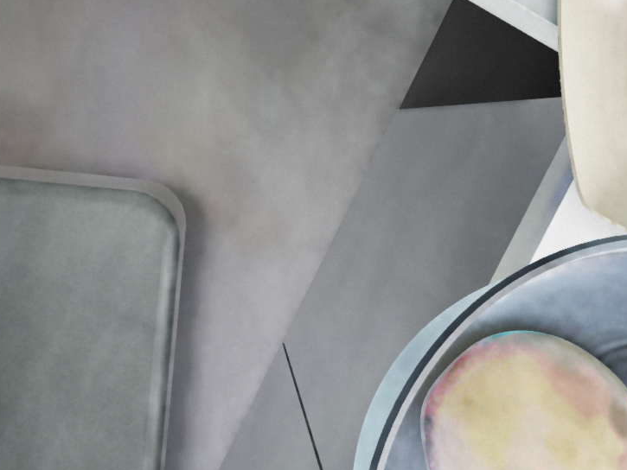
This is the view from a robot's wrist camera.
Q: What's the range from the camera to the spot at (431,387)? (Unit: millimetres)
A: 280 millimetres.
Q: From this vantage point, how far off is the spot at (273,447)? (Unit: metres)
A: 0.913 metres.
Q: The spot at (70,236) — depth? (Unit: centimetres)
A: 92.0 centimetres.
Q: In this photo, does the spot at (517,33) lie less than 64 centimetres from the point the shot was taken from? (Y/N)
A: N.
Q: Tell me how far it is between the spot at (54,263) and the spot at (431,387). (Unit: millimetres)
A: 728 millimetres.
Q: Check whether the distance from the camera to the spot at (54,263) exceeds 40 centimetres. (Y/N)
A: Y.
